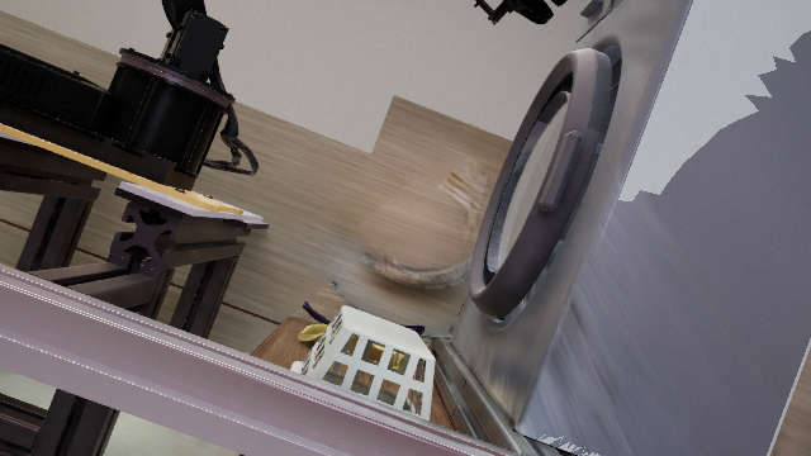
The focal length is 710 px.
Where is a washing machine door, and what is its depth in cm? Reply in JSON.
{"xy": [555, 166], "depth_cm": 50.3}
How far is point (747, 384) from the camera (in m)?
0.442
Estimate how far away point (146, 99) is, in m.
0.550
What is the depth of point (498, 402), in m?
0.503
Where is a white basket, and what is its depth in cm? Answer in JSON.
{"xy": [363, 323], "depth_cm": 46.5}
